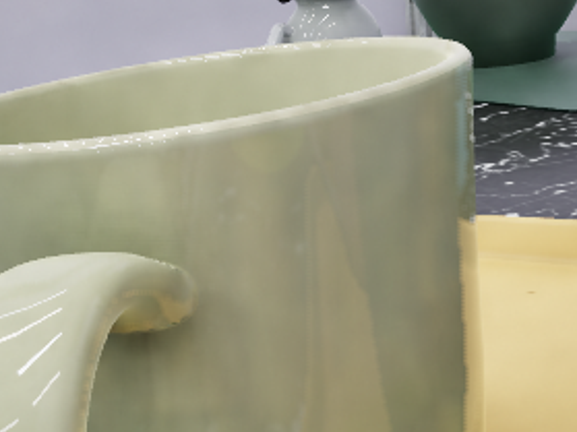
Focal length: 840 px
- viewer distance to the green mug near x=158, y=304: 8.8 centimeters.
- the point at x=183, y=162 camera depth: 9.1 centimeters.
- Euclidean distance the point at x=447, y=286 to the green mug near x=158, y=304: 4.5 centimeters.
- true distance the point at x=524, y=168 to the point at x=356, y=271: 33.0 centimeters.
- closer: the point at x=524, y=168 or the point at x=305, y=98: The point at x=305, y=98.
